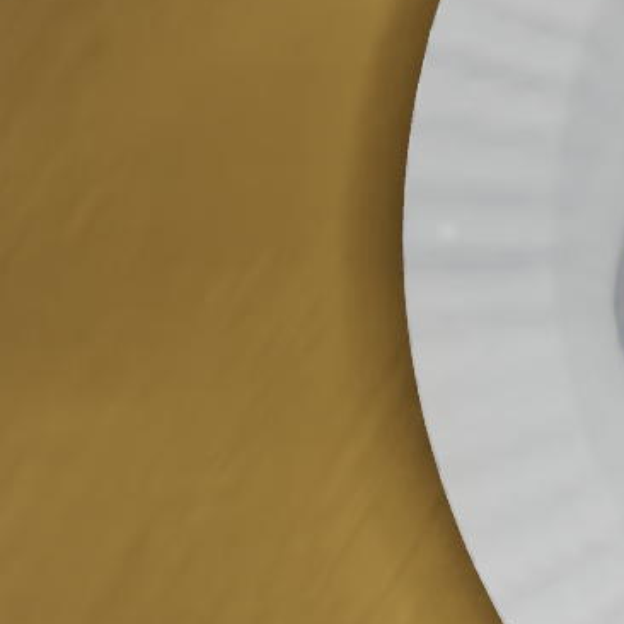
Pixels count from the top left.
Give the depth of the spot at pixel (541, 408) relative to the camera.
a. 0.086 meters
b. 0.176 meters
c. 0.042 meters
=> b
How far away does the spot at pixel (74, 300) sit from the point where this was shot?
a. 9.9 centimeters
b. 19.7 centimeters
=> b
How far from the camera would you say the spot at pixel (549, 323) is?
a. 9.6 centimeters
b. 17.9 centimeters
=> b
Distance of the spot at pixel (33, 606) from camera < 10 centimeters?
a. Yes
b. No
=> b
